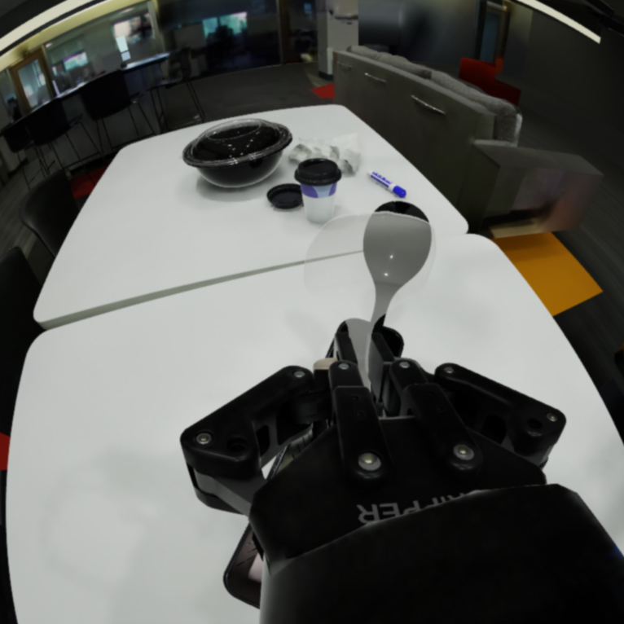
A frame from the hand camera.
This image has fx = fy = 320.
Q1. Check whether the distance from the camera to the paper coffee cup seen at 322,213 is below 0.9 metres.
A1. yep

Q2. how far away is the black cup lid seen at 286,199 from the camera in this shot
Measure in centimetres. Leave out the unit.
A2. 62.7

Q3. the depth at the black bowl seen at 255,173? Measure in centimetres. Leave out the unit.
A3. 62.7

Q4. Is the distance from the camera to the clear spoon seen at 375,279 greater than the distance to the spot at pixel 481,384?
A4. yep

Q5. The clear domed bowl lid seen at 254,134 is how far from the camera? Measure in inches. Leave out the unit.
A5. 23.0

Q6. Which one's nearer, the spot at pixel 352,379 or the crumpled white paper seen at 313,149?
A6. spot at pixel 352,379

